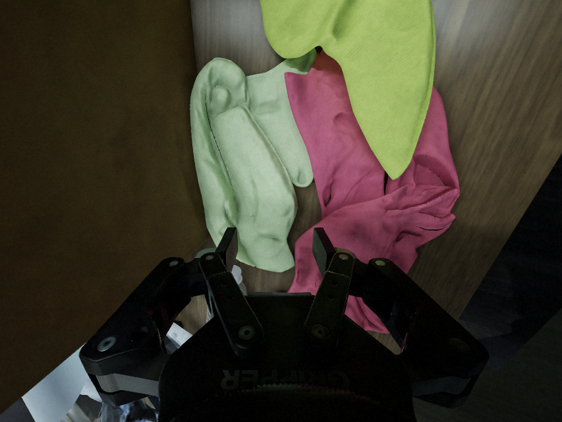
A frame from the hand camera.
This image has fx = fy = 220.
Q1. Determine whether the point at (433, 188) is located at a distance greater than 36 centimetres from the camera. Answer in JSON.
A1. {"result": false}

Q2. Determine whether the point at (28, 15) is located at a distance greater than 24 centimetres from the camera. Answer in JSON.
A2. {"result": false}

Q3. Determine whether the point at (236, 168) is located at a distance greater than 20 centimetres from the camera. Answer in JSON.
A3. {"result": true}

